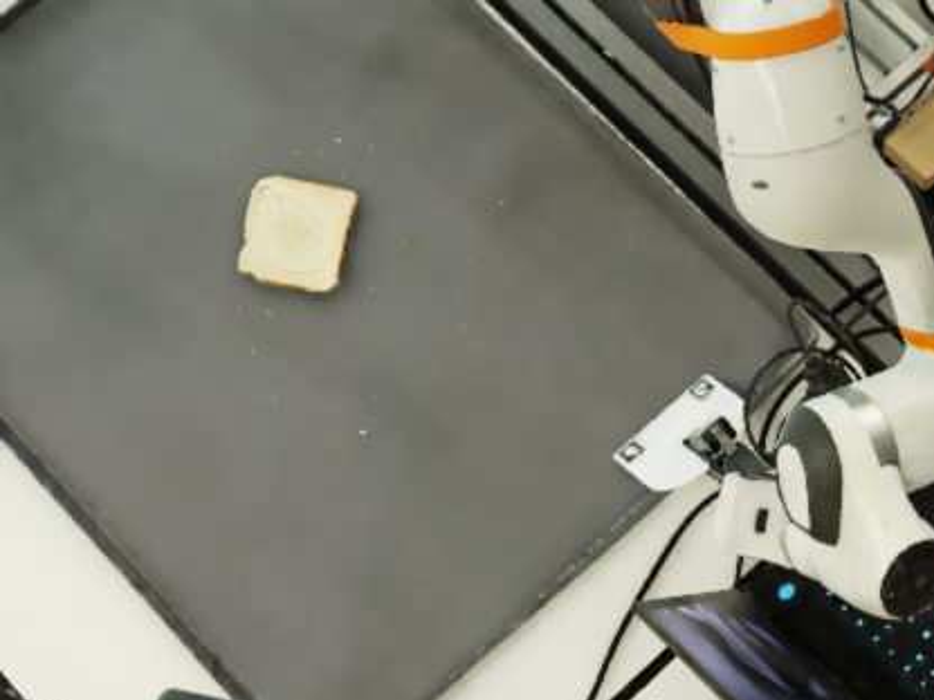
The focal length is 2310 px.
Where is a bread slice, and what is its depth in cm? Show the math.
Pixel: (290, 245)
Opposite edges: (251, 227), (320, 239)
Size in pixels = sqrt((320 - 251)^2 + (239 - 227)^2) = 70 px
Real size ≈ 6.7 cm
Depth = focal length * real size / size in pixels = 2310 * 6.7 / 70 = 221.1 cm
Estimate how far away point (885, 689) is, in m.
2.01
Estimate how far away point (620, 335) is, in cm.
215.4
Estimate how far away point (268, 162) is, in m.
2.22
